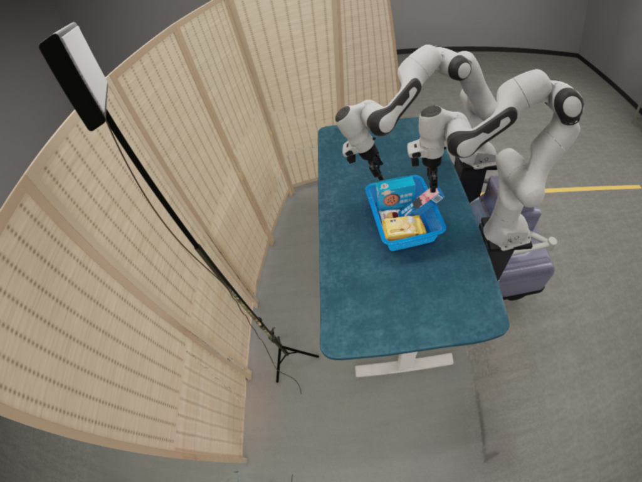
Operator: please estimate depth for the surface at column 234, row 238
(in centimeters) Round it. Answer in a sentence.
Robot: The camera is 188cm from the surface at column 234, row 238.
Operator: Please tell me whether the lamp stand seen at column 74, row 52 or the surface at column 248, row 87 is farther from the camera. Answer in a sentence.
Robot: The surface at column 248, row 87 is further away.
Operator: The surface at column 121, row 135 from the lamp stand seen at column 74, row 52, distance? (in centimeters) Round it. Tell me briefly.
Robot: Roughly 25cm in a straight line.
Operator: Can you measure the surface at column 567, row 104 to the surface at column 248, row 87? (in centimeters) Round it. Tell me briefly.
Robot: About 174cm.
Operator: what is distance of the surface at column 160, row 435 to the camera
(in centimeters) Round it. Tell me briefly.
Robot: Roughly 96cm.
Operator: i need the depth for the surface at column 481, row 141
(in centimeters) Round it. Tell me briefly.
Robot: 91cm from the camera.
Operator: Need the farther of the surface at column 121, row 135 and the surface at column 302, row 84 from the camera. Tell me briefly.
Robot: Looks like the surface at column 302, row 84.
